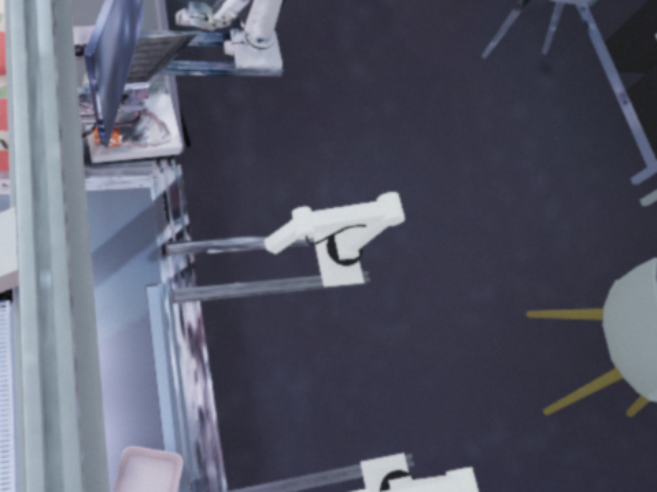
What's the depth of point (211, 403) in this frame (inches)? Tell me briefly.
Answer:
58.3 inches.
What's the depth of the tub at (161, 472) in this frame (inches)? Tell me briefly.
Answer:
54.4 inches.
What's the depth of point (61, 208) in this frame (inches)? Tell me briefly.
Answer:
21.1 inches.
